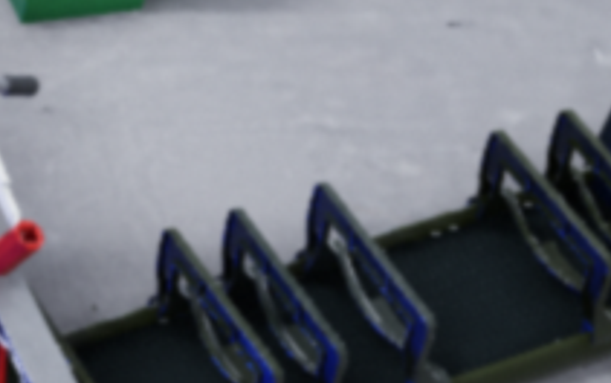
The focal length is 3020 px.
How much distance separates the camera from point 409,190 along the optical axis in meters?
1.62

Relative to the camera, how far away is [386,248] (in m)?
1.57

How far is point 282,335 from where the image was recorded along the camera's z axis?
58.64 inches

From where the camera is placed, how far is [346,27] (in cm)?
170.8

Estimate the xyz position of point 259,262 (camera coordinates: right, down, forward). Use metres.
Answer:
(-0.022, 0.034, 1.469)

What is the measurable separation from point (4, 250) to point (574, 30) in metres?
0.50

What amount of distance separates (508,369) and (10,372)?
0.26 meters

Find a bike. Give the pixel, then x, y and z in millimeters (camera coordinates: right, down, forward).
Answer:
(36,378), at (-119, 83, 1335)

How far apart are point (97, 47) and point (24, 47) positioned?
4.0cm

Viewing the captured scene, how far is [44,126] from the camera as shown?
1602mm

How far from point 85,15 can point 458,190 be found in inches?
9.02

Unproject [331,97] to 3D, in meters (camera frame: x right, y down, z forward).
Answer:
(0.014, -0.052, 1.663)

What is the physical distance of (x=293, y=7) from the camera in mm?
1712

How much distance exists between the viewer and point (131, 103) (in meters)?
1.63

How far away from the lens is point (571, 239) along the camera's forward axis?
5.002 feet
